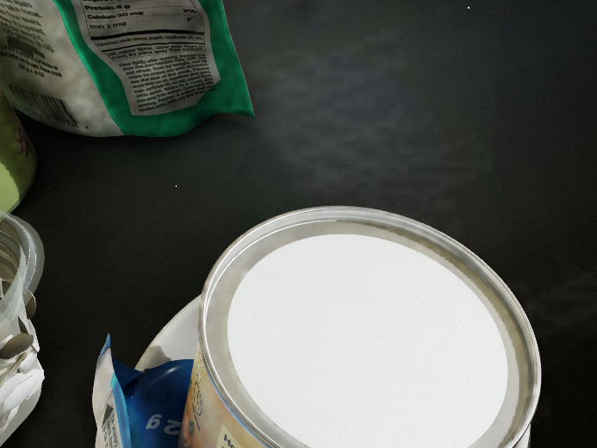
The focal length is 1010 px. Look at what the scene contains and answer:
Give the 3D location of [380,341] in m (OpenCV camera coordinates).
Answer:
(0.020, 0.029, 0.252)

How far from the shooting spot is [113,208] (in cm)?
44.2

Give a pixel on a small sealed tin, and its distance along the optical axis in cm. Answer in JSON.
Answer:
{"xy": [226, 440], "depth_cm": 23.7}

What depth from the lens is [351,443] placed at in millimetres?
230

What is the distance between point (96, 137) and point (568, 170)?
218 millimetres

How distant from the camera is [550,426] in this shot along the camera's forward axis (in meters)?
0.329

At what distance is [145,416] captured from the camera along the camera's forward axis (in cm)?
28.8

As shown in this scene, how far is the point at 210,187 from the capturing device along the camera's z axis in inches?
17.24

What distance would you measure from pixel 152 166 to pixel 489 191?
6.01 inches

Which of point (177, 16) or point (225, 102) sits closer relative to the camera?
point (177, 16)

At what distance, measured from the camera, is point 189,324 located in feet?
1.007

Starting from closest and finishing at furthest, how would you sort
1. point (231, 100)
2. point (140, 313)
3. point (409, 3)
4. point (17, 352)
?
point (17, 352), point (140, 313), point (231, 100), point (409, 3)

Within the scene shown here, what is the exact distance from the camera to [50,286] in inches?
16.42

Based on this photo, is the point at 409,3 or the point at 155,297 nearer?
the point at 155,297

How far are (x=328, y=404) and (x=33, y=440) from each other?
0.171 metres

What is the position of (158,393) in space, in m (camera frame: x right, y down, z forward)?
(-0.041, 0.049, 0.294)

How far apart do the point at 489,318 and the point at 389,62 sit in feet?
0.755

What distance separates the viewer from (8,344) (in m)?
0.335
